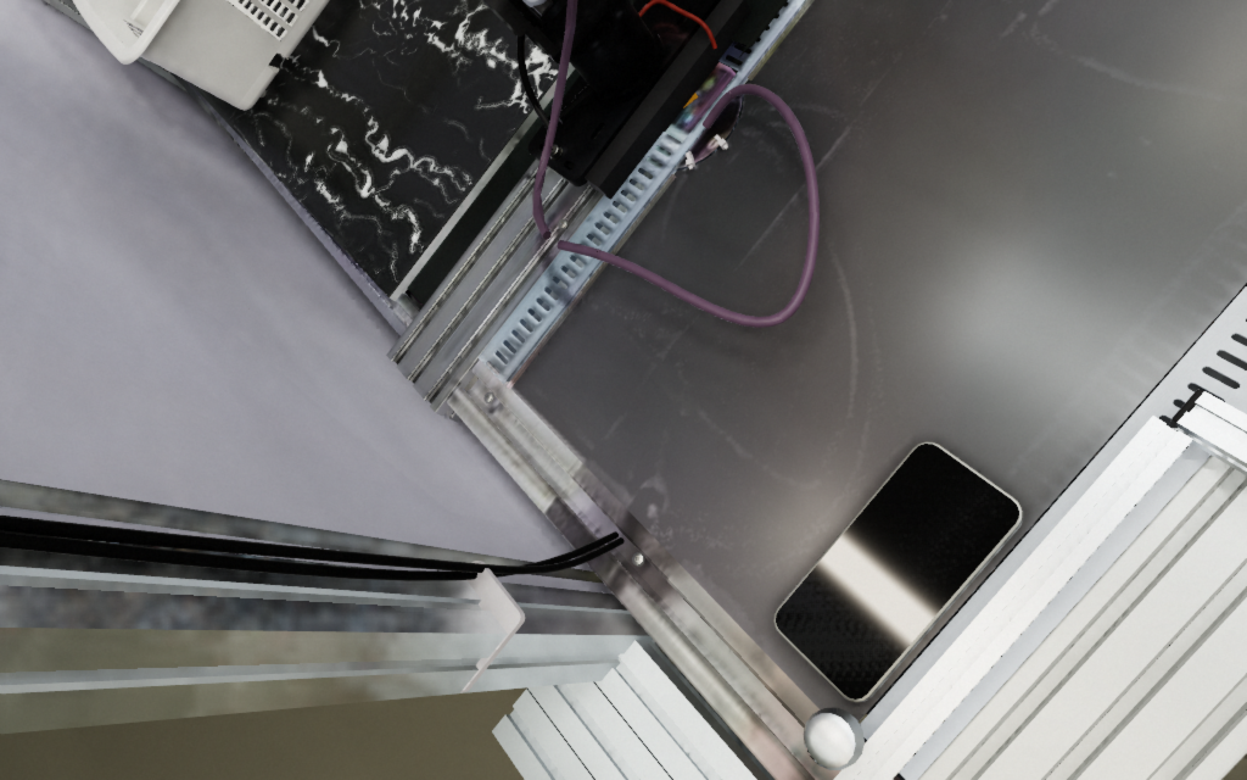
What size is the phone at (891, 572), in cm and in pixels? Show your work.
Physical span ≈ 14.5 cm
Edge pixels: (811, 665), (978, 473)
Apparent span = sqrt((978 - 811)^2 + (665 - 473)^2) = 254 px
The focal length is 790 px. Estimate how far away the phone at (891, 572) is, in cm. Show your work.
Distance from the camera = focal length * physical span / apparent span = 790 * 14.5 / 254 = 45.1 cm
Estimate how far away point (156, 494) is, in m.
0.318
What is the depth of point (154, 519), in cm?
30.1
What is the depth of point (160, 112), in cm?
90.9
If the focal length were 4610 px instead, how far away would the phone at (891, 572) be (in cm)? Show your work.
Distance from the camera = focal length * physical span / apparent span = 4610 * 14.5 / 254 = 263.2 cm
